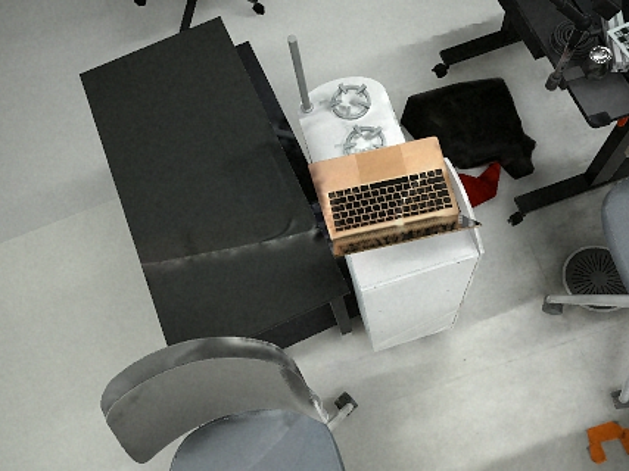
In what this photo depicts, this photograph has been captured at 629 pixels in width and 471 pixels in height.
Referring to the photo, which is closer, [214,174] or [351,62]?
[214,174]

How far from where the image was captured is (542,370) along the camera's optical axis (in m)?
2.004

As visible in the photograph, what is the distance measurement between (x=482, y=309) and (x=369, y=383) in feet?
1.600

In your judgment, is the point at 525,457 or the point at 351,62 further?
the point at 351,62

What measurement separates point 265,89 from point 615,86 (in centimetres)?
107.5

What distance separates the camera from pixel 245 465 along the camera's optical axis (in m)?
1.570

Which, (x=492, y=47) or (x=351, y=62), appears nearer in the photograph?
(x=492, y=47)

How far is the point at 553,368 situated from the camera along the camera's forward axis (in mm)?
2001

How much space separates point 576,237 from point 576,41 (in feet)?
3.241

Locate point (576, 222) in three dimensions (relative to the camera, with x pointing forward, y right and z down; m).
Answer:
(2.182, 0.985, -0.047)

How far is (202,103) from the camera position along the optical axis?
6.239ft

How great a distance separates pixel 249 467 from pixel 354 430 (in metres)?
0.540

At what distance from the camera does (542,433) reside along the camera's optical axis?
1930mm

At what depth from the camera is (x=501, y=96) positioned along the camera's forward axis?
7.677 feet

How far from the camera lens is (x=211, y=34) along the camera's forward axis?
2004mm

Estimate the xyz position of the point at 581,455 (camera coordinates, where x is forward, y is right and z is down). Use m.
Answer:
(1.892, 0.869, 0.718)

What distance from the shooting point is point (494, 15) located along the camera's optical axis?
2.577 m
